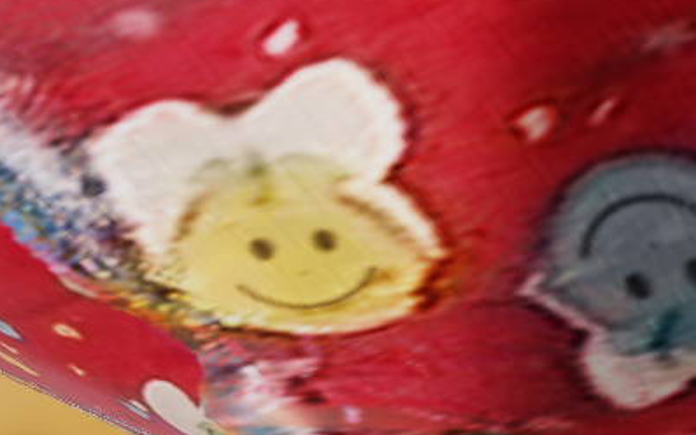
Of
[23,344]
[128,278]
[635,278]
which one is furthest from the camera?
[23,344]

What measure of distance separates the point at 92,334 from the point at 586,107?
0.092 meters

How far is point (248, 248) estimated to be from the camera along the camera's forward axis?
18.5 centimetres

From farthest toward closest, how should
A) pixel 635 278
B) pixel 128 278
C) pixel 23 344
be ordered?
pixel 23 344, pixel 128 278, pixel 635 278

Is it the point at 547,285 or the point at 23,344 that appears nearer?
the point at 547,285

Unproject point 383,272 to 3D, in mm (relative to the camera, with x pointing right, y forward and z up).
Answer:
(4, 180, -7)

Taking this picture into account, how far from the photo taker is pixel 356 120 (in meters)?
0.170

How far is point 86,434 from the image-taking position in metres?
0.773

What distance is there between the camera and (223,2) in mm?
166

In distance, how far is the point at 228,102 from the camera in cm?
17.3

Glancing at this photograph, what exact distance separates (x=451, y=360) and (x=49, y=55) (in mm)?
64

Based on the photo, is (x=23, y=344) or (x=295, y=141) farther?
(x=23, y=344)

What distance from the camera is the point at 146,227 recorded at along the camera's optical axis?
189mm

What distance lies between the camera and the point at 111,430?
77.0 cm

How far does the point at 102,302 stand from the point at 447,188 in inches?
2.38

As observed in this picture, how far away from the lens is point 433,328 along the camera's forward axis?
0.602 ft

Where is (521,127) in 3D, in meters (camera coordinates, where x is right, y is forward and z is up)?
(0.020, 0.164, 0.010)

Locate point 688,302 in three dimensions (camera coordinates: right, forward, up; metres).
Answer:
(0.041, 0.169, -0.010)

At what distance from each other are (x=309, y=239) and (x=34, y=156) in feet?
0.124

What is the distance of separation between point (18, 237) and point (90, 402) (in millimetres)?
69

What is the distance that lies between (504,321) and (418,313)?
0.011 metres

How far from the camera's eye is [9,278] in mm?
212

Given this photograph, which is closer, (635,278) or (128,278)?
(635,278)
